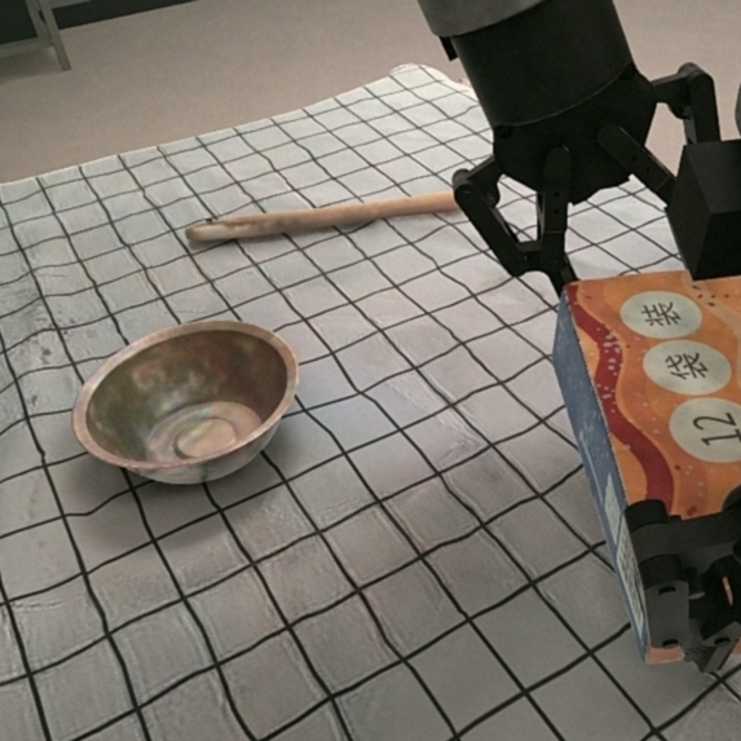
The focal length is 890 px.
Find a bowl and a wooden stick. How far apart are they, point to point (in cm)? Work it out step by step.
Bowl: pixel (219, 375), depth ≈ 58.5 cm
Wooden stick: pixel (417, 204), depth ≈ 75.0 cm
Gap across the image ≈ 18.6 cm
Depth gap = 75.0 - 58.5 = 16.5 cm
Distance = √(gap across the image² + depth gap²) = √(18.6² + 16.5²) = 24.9 cm
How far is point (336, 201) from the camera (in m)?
0.784
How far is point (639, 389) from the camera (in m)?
0.398
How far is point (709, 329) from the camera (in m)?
0.432
